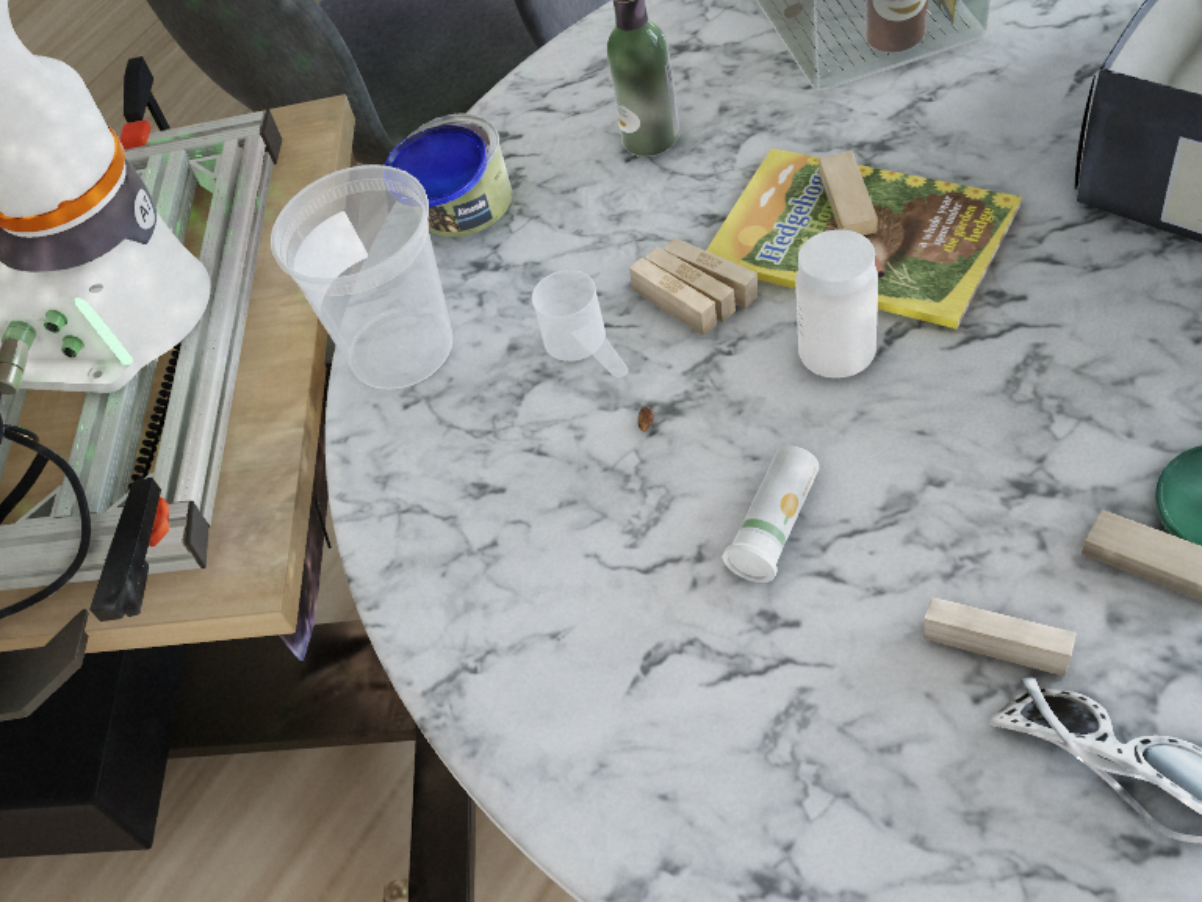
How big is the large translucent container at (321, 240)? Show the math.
True size: about 16.4 cm
Edges: (339, 170), (379, 388)
Size in the image = sqrt((379 - 339)^2 + (388 - 170)^2) = 222 px
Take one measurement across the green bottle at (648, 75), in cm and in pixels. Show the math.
True size: about 4.7 cm
Edges: (612, 81), (671, 72)
Size in the image = sqrt((671 - 612)^2 + (81 - 72)^2) = 60 px
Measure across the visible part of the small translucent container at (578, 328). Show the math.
True size: about 4.7 cm
Edges: (543, 342), (602, 319)
Size in the image = sqrt((602 - 543)^2 + (342 - 319)^2) = 63 px
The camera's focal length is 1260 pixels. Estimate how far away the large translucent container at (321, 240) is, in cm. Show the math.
Distance = focal length * true size / size in the image = 1260 * 16.4 / 222 = 93.1 cm
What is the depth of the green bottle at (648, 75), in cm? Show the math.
Distance = focal length * true size / size in the image = 1260 * 4.7 / 60 = 98.7 cm
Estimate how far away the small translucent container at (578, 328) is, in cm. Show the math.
Distance = focal length * true size / size in the image = 1260 * 4.7 / 63 = 94.0 cm
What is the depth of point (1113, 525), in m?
0.733
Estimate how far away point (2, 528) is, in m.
0.970
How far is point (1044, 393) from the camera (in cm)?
81.6
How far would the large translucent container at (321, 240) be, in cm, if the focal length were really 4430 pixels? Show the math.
Distance = focal length * true size / size in the image = 4430 * 16.4 / 222 = 327.3 cm
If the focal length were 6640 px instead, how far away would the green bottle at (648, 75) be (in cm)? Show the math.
Distance = focal length * true size / size in the image = 6640 * 4.7 / 60 = 520.1 cm
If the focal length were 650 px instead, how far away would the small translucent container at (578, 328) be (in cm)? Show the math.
Distance = focal length * true size / size in the image = 650 * 4.7 / 63 = 48.5 cm
